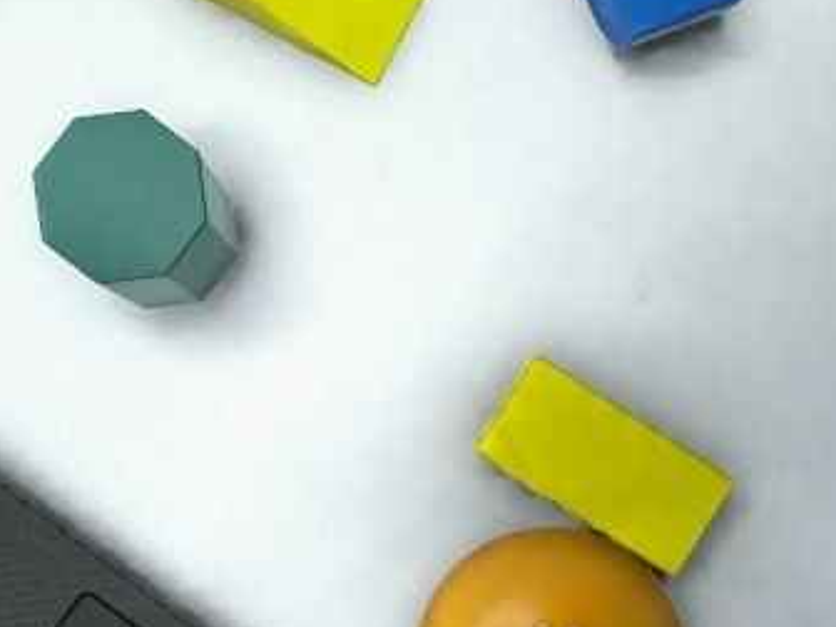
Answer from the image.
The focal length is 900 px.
1. What does the yellow block seen at x=598, y=473 measure across?
0.029 m
2. The yellow block seen at x=598, y=473 — real length?
0.061 m
3. How much jaw opening does the green octagonal block seen at x=150, y=250 require?
0.052 m
